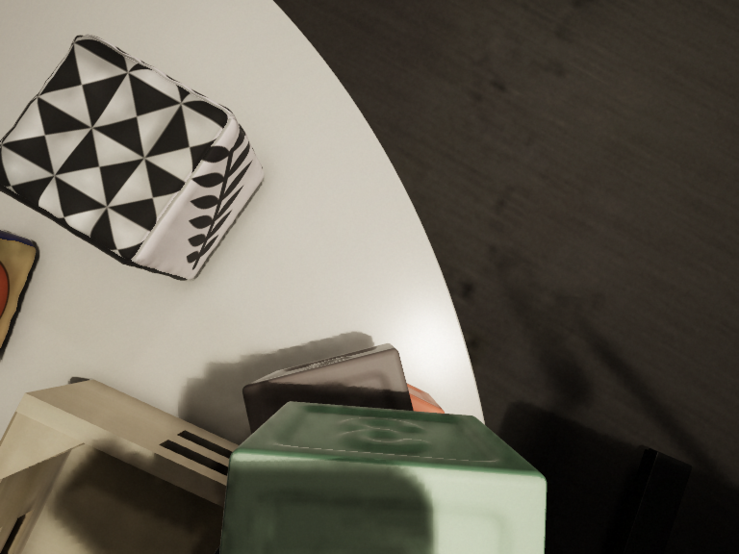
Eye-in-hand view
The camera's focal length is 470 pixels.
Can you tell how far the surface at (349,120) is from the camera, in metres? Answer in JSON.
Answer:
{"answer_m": 0.276}
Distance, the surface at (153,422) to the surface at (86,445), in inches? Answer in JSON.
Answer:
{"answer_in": 2.0}
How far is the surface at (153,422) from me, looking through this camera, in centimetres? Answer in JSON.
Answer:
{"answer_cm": 23.6}
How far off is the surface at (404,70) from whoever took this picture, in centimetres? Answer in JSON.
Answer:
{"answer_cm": 103.0}
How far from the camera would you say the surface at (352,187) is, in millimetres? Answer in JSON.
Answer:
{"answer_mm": 272}
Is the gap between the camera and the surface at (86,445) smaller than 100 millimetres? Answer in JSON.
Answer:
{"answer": false}
